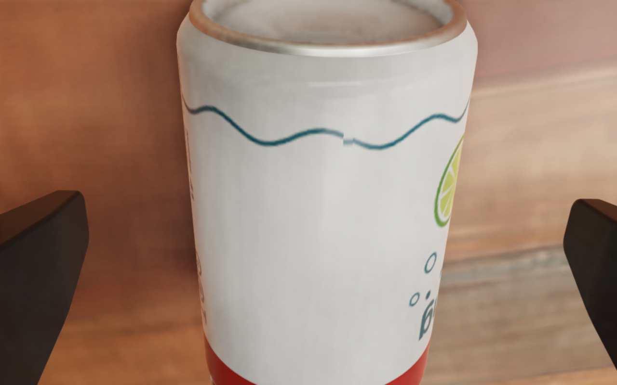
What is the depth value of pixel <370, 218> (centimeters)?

10.1 cm

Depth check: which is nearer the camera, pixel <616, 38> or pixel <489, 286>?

Pixel <616, 38>

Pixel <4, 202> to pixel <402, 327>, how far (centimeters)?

10.6 cm

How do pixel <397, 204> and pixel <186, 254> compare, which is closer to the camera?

Pixel <397, 204>

